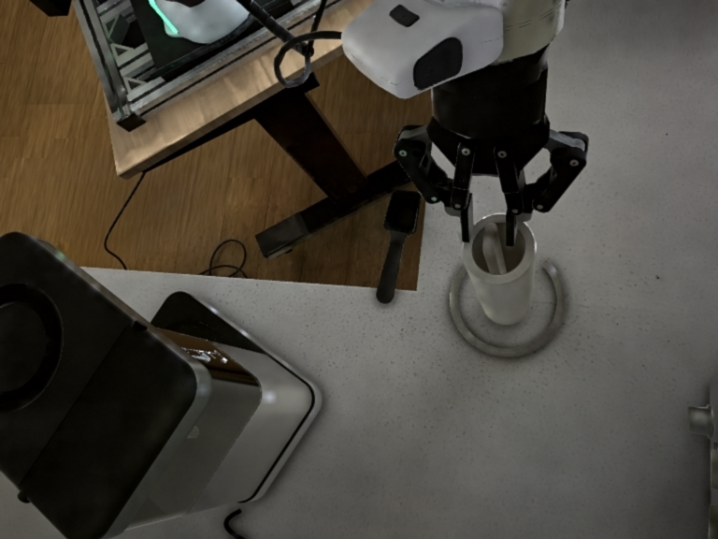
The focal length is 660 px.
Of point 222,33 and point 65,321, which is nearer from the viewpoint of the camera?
point 65,321

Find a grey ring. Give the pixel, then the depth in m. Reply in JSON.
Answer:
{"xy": [550, 268], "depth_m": 0.812}

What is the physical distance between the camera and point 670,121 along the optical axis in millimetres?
824

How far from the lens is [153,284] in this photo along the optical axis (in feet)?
3.176

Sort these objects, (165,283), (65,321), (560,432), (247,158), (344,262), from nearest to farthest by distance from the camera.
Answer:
1. (65,321)
2. (560,432)
3. (165,283)
4. (344,262)
5. (247,158)

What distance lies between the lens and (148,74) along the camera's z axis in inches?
47.04

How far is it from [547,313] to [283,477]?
1.289 ft

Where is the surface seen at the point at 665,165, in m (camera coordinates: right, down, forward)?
(0.375, -0.128, 0.814)

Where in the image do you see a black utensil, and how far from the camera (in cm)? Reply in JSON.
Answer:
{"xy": [404, 218], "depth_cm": 88.4}

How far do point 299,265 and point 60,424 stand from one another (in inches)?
53.50

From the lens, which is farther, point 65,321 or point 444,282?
point 444,282

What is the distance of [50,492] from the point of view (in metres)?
0.552

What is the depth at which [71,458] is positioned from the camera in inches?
21.79

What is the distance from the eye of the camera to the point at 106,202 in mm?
2141

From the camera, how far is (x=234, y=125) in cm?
118.4

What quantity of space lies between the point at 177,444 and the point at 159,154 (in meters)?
0.735

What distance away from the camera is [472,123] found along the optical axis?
0.416 meters

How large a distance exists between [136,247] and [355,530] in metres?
1.484

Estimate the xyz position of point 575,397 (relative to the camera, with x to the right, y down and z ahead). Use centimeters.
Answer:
(25.5, 15.0, 78.2)
